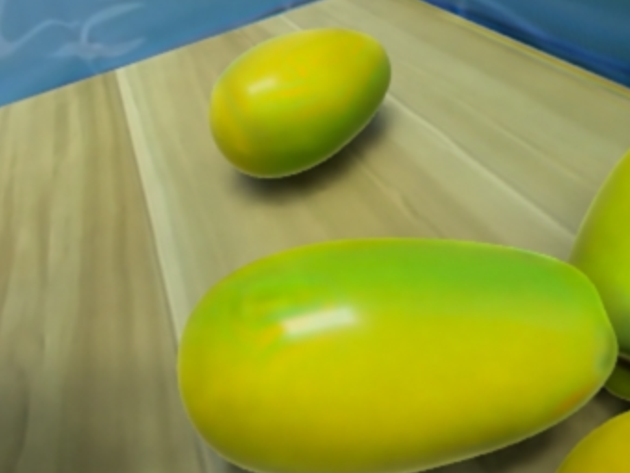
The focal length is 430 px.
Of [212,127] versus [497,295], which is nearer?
[497,295]

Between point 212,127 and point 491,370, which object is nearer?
point 491,370

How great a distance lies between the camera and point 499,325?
97 millimetres

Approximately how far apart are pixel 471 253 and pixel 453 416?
0.130ft

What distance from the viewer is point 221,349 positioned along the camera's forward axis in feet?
0.319

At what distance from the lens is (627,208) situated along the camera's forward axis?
13.0 cm

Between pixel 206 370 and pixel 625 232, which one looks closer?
pixel 206 370

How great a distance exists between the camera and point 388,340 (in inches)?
3.63

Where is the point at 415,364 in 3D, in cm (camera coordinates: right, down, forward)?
(2.1, 2.8, 9.2)

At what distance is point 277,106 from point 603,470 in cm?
17.3

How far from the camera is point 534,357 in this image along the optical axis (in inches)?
3.80

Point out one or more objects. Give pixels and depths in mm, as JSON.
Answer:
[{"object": "yellow papaya", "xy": [286, 84], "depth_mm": 202}, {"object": "green tinged papaya", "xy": [315, 355], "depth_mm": 91}]

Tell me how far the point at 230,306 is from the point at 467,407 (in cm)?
5.8

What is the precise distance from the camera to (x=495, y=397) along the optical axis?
95 mm

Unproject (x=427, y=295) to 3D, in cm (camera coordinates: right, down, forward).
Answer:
(2.5, 1.4, 9.8)

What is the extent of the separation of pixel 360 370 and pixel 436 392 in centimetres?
1.7

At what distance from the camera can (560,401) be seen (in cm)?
10.0

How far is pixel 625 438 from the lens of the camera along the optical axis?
0.081m
